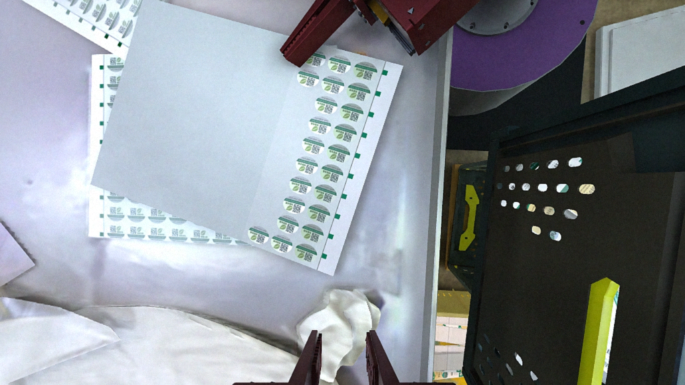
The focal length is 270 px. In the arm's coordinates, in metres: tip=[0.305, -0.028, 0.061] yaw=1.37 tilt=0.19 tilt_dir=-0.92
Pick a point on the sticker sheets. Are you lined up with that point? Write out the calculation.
Sticker sheets: pixel (135, 221)
Where the gripper would land: (353, 297)
Offset right in the image ≈ -0.244 m
Offset up in the image ≈ 0.068 m
Image right, in the arm's axes = (cos(yaw), sin(yaw)) = (cos(1.37), sin(1.37)) = (0.199, 0.980)
Image up, in the arm's axes = (-sin(yaw), cos(yaw)) = (-0.980, 0.199)
Move = offset right × image right + offset up × image up = -0.244 × (0.199, 0.980) + 0.068 × (-0.980, 0.199) = (-0.115, -0.226) m
Target = tip + move = (0.305, -0.028) + (-0.115, -0.226) = (0.190, -0.254) m
Distance to move = √((-0.115)² + (-0.226)²) = 0.254 m
Lined up (within 0.02 m)? 0.254 ≥ 0.02, so no
